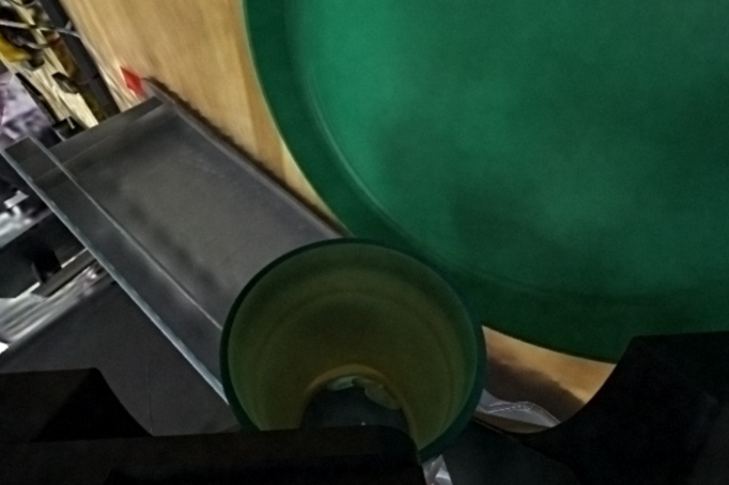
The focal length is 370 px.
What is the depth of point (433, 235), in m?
0.180
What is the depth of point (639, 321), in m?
0.123
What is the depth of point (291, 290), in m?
0.138
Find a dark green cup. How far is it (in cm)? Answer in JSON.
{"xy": [437, 334], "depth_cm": 13.0}
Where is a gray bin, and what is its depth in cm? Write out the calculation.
Position in the image: (167, 181)
Endpoints: (113, 276), (244, 158)
Size in pixels = √((244 - 113)² + (276 - 158)²) = 176 px
True size ≈ 11.6 cm
Depth = focal length × true size / size in pixels = 370 × 11.6 / 176 = 24.4 cm
